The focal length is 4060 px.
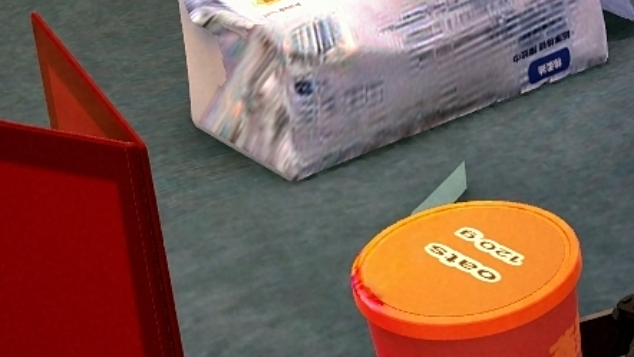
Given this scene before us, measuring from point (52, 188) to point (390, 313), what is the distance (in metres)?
0.167

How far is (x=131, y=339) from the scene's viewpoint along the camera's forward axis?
1801 millimetres

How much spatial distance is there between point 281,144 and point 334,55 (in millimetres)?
58

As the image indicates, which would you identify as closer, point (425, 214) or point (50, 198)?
point (50, 198)

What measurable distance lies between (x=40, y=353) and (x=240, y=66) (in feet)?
1.325

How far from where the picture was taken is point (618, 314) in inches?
74.99

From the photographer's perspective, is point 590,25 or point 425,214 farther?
point 590,25

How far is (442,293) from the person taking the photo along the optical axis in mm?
1838

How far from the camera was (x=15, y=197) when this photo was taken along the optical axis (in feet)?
5.892

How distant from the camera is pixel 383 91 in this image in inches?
87.10

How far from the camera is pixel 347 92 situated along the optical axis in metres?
2.201

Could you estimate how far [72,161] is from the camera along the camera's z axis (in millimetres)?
1767

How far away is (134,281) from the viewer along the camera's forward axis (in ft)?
5.850

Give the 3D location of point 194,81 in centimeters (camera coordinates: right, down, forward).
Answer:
(-6.8, -5.4, 226.3)

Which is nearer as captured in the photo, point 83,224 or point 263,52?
point 83,224

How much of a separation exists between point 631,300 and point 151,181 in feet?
0.881

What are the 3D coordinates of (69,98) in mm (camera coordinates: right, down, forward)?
(-112, -37, 1844)
